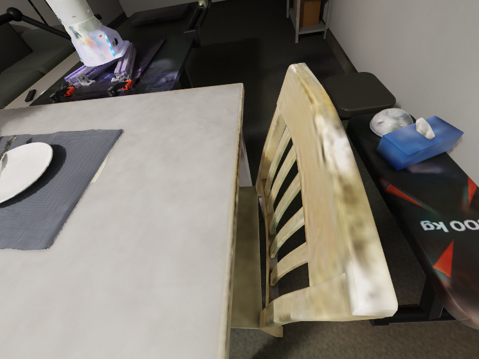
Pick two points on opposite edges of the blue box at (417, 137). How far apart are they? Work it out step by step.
Actual size ~ 13.3 cm
Endpoints: (412, 124), (426, 158)
Apparent size = sqrt((426 - 412)**2 + (158 - 124)**2) = 37 px
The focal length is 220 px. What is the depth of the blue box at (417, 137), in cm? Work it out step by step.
Distance = focal length * actual size / apparent size = 220 * 13.3 / 37 = 79.1 cm
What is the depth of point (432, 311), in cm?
75.7
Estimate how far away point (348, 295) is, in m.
0.181
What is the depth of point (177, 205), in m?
0.417
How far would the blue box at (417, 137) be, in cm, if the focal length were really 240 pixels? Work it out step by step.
Distance = focal length * actual size / apparent size = 240 * 13.3 / 37 = 86.3 cm
